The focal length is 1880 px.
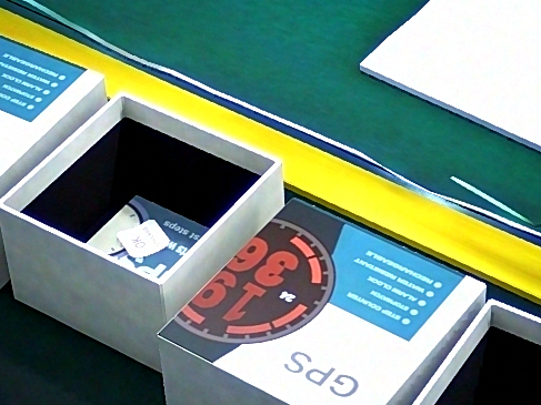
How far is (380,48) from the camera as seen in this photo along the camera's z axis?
99.7 cm

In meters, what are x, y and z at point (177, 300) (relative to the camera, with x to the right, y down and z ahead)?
(-0.041, 0.043, 0.822)

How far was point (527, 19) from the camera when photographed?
39.72 inches

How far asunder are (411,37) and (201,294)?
263 mm

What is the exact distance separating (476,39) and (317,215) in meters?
0.213

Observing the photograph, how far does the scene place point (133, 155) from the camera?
3.020 feet

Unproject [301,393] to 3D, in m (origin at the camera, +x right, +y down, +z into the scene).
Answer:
(0.012, 0.077, 0.755)

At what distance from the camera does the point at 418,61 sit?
987mm

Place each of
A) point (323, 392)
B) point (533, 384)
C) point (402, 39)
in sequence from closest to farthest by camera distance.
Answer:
point (323, 392)
point (533, 384)
point (402, 39)

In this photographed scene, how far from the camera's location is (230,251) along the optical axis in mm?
847

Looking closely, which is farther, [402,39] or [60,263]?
[402,39]

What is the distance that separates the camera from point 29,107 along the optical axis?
0.891 metres

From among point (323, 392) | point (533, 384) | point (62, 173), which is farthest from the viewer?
point (62, 173)

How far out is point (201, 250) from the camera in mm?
824

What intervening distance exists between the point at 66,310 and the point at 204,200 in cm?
9.1

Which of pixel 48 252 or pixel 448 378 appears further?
pixel 48 252

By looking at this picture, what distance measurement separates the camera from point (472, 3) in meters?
1.021

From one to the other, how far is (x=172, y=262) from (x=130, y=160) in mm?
62

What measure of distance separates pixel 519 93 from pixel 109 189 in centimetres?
21.7

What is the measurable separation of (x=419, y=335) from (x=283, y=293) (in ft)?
0.202

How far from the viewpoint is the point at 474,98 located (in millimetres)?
964

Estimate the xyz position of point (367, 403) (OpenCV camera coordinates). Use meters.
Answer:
(0.038, 0.080, 0.749)

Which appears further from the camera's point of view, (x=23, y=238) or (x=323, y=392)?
(x=23, y=238)
